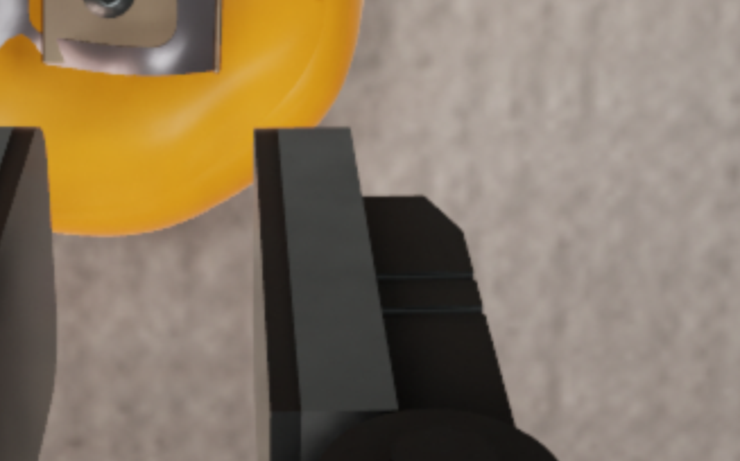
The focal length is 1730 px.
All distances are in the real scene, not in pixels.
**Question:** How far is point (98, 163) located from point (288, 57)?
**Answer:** 2.5 centimeters

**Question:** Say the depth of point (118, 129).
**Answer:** 19.7 centimeters

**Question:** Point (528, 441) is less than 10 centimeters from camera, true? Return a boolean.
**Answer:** true

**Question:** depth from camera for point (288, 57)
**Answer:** 19.7 centimeters

